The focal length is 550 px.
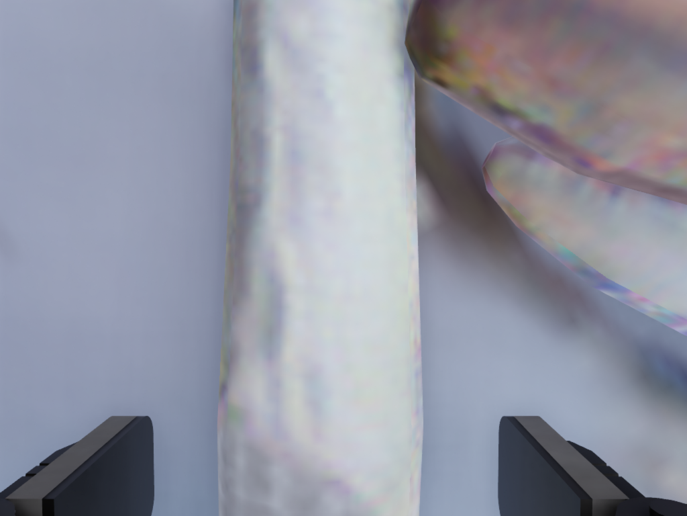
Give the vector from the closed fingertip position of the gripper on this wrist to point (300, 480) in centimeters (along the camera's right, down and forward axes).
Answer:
(-0.3, -0.6, -2.5)

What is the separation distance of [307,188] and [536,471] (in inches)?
2.33

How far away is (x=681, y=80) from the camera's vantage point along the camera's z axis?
0.243 ft

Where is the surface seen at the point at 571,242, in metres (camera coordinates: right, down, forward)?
(0.043, -0.003, 0.103)

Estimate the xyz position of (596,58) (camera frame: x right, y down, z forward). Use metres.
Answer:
(0.035, -0.028, 0.076)

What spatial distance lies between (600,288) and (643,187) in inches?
0.92

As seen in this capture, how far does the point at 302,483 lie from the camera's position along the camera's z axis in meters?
0.086

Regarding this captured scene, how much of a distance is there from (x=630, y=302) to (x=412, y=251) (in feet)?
0.151

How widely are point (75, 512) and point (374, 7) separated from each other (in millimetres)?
90

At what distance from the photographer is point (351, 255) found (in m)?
0.088

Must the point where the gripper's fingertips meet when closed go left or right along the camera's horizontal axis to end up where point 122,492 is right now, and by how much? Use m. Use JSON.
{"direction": "left", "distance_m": 0.035}

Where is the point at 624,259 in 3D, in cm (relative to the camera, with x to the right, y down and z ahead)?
(5.1, 0.0, 9.9)

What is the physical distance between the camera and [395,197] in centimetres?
9.3

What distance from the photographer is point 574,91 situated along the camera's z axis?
80 mm

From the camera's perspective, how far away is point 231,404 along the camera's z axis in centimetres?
9.3

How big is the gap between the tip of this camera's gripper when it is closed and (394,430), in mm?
27

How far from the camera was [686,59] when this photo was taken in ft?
0.240

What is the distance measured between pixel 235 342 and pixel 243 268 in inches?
0.50

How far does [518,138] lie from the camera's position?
10.0cm

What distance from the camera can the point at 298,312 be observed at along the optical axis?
3.44 inches

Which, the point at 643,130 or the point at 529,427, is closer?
the point at 643,130

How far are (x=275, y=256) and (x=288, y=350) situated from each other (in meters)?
0.015

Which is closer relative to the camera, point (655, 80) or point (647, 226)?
point (655, 80)
